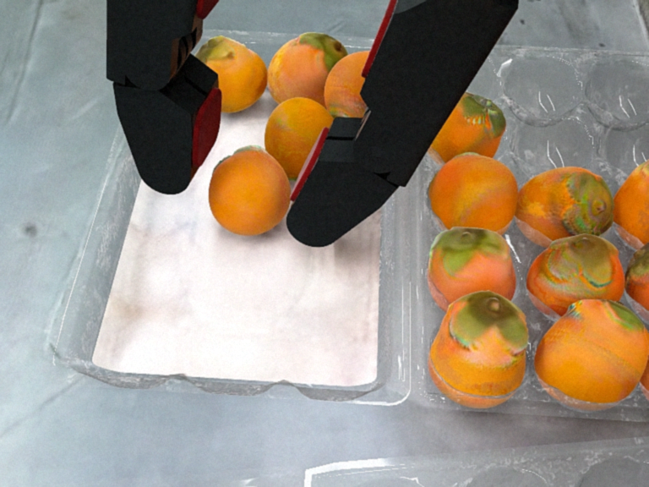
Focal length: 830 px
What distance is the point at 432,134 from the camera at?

~33.1cm.

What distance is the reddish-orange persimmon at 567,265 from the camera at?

~36.2cm.

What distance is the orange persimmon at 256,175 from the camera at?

~39.0cm.

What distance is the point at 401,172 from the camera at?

~34.4cm.

